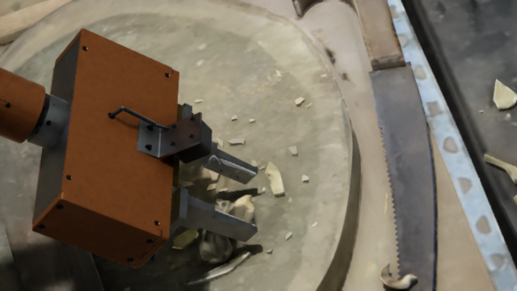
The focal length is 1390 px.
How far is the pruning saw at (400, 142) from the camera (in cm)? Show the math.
True size ≈ 3.7 cm
Edge pixels: (382, 146), (429, 137)
Size in pixels = √((429 − 382)² + (146 − 137)²) = 48 px
Depth = focal length × true size / size in pixels = 1390 × 3.7 / 48 = 107.1 cm
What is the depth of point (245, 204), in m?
1.05
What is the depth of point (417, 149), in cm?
108.2
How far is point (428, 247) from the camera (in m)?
1.02
